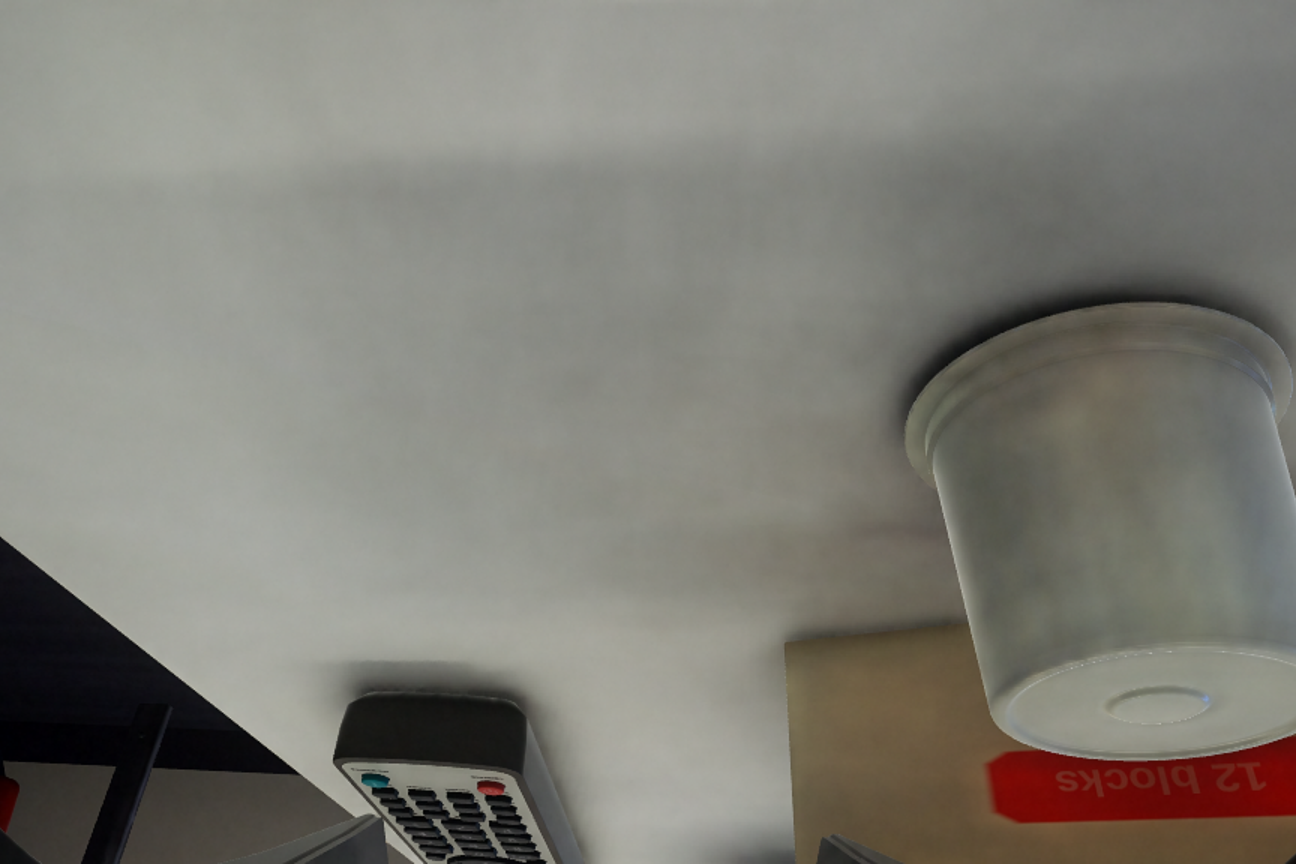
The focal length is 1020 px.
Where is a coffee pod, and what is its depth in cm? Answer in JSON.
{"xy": [1104, 461], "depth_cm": 12.0}
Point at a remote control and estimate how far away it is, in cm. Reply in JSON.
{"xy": [452, 764], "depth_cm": 25.1}
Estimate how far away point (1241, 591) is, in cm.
10.8
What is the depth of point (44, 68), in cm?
11.8
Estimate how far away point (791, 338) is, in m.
0.143
